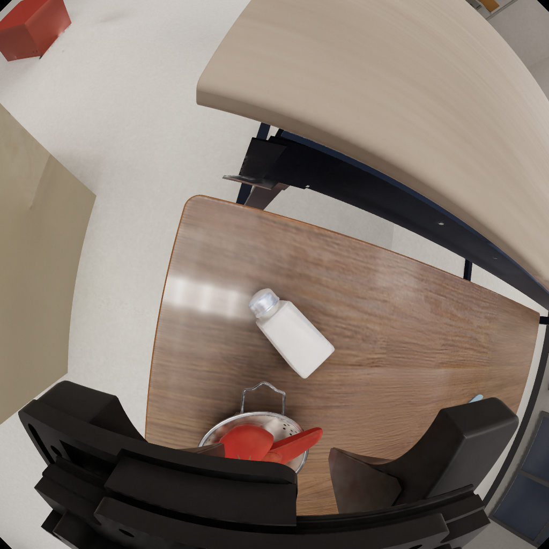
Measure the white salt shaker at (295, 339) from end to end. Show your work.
True span: about 7.8 cm
Edges: (253, 295), (320, 365)
Span in the image = sqrt((320 - 253)^2 + (365 - 295)^2) = 97 px
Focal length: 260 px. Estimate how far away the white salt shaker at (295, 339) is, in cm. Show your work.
Depth = focal length * true span / span in the image = 260 * 7.8 / 97 = 20.9 cm
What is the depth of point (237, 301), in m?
0.220
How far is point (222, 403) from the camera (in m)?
0.215
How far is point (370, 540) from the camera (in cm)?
1.9
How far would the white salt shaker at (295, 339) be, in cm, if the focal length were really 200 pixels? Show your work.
Depth = focal length * true span / span in the image = 200 * 7.8 / 97 = 16.1 cm
